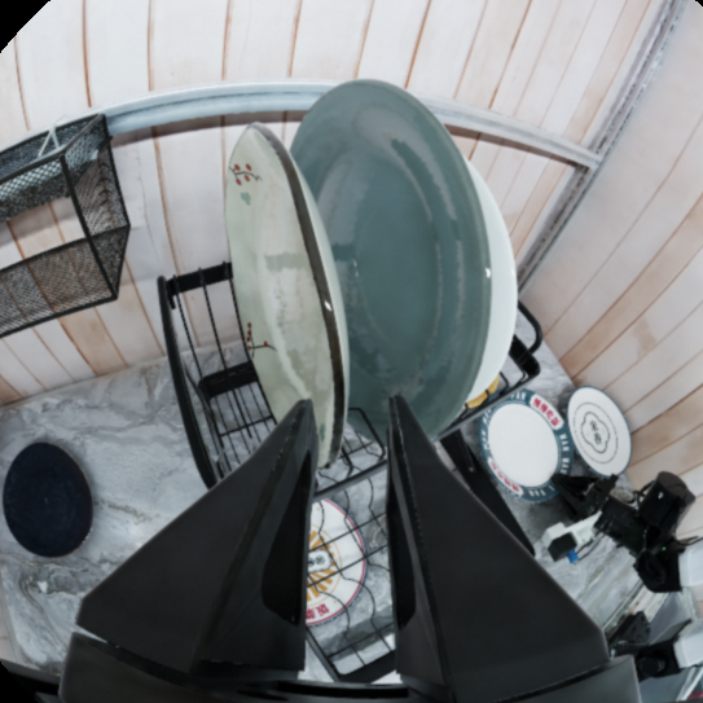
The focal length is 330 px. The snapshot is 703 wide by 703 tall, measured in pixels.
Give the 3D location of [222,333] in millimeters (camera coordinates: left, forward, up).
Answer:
(215, 522, 30)

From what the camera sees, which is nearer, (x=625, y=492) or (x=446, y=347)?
(x=446, y=347)

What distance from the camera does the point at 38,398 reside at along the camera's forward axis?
38.7 cm

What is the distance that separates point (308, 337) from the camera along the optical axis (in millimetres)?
166

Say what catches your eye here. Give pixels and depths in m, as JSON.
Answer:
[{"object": "white plate", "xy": [593, 420], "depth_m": 0.527}, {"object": "dark plate", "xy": [51, 506], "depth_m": 0.297}, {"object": "cream plate", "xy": [281, 256], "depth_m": 0.173}]

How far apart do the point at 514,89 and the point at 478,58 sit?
0.278 feet

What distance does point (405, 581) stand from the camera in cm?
6.7

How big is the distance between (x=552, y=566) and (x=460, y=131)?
658 mm

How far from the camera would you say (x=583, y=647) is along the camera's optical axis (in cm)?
1.9

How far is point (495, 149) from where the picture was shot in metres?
0.417

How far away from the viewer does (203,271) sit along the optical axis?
0.258 m

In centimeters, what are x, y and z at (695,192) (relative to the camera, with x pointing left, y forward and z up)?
(-57.1, 28.9, 27.6)

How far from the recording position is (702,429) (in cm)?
35.3

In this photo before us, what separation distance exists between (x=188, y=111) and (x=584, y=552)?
771 millimetres

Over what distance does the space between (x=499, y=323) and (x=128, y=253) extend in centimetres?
41.8

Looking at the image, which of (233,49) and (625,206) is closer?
(233,49)

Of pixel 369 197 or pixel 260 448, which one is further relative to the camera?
pixel 369 197

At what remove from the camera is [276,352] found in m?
0.248
